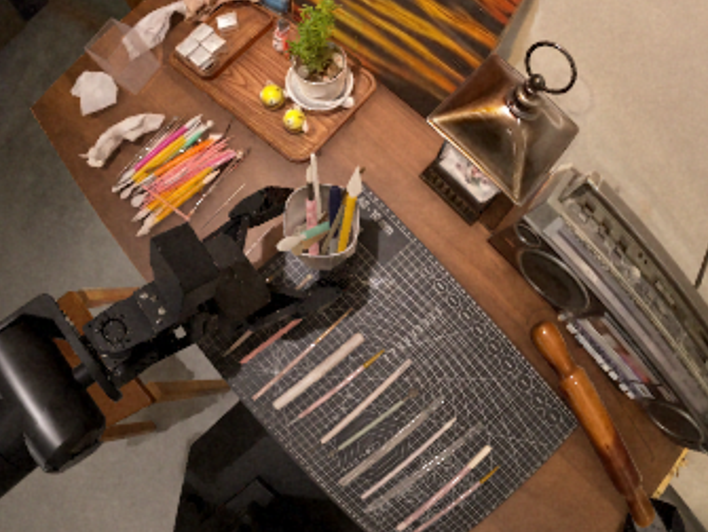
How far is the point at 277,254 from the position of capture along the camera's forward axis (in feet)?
1.689

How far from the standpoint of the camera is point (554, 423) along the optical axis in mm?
491

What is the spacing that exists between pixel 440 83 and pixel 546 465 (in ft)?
1.709

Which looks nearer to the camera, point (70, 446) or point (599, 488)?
point (70, 446)

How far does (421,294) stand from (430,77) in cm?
27.1

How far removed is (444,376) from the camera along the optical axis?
498 millimetres

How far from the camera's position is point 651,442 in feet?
1.602

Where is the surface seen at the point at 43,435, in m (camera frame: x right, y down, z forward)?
(-0.223, 0.138, 0.231)

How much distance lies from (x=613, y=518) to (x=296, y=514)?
68.8cm

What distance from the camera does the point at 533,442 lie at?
48.8 centimetres

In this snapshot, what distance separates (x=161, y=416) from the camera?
47.00 inches

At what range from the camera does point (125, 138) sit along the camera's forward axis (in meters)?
0.522

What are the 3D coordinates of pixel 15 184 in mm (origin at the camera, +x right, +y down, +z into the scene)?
(-1394, -297, 1286)

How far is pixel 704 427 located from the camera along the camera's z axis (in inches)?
14.65

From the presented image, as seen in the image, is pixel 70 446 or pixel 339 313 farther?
pixel 339 313

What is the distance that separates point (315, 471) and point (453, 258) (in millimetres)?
319

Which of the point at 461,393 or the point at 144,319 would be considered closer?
the point at 144,319
